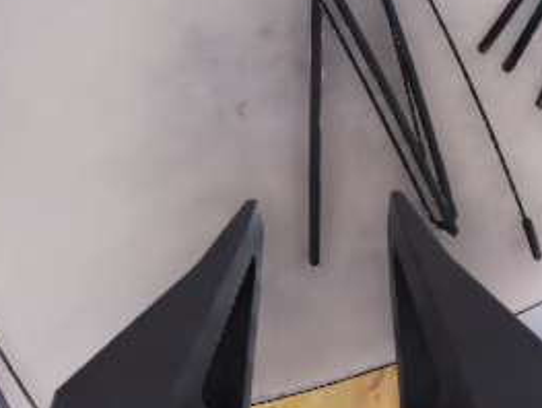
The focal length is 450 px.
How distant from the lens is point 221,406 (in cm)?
10.5

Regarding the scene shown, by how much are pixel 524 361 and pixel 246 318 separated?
0.071m

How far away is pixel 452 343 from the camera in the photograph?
62 mm

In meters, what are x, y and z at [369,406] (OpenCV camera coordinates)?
(0.052, 0.114, 0.228)

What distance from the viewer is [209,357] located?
0.257 ft

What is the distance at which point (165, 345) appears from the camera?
7.0cm

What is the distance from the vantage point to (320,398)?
0.204m

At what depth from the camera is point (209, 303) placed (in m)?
0.080

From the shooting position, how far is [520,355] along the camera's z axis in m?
0.056

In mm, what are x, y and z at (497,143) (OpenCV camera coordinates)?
(74, -19, 132)

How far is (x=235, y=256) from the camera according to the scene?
0.096 metres

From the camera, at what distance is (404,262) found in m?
0.094

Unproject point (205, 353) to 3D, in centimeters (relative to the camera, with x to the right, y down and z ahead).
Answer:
(-1.2, 2.6, 7.6)
